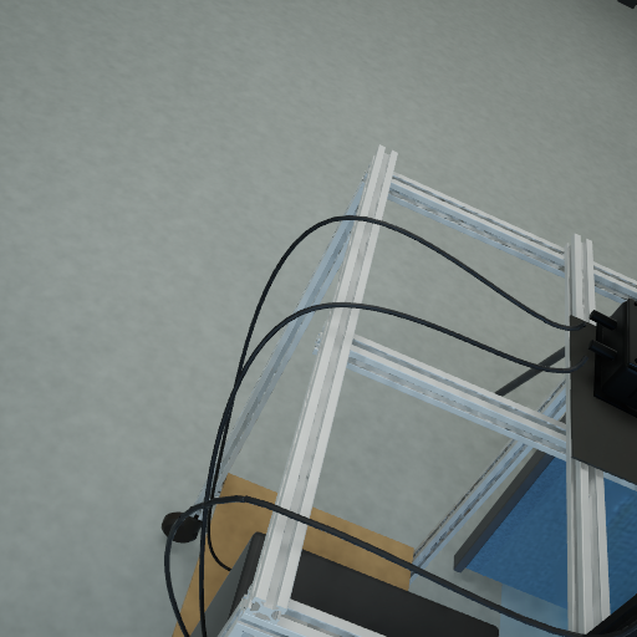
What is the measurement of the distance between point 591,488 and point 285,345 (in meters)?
0.46

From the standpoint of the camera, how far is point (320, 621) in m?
0.56

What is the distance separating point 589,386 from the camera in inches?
29.86

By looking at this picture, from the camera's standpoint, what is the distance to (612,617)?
573mm

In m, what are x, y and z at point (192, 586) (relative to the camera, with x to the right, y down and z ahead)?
(-0.151, 0.321, 1.135)

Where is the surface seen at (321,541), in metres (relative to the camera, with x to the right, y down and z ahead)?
(0.004, 0.294, 1.247)

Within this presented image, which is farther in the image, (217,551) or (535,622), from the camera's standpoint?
(217,551)

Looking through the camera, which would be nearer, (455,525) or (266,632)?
(266,632)

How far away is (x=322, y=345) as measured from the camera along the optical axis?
27.30 inches

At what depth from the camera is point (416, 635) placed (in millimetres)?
847

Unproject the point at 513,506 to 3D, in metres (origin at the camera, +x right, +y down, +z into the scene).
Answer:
(0.290, 0.281, 1.411)

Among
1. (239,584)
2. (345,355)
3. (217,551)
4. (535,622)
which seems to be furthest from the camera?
(217,551)

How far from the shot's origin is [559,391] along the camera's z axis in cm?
104.0

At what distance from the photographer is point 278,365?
1.10 meters

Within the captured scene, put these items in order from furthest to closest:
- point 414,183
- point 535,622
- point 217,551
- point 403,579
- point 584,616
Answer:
point 403,579, point 217,551, point 414,183, point 584,616, point 535,622

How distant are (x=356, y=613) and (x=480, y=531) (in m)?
0.66

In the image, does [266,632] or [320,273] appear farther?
[320,273]

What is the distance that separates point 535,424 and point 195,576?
56.1 centimetres

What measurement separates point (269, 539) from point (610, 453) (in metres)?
0.29

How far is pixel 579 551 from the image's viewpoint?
0.65m

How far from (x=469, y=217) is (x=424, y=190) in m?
0.05

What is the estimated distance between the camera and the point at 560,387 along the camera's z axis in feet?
3.45

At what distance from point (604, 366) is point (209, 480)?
13.06 inches
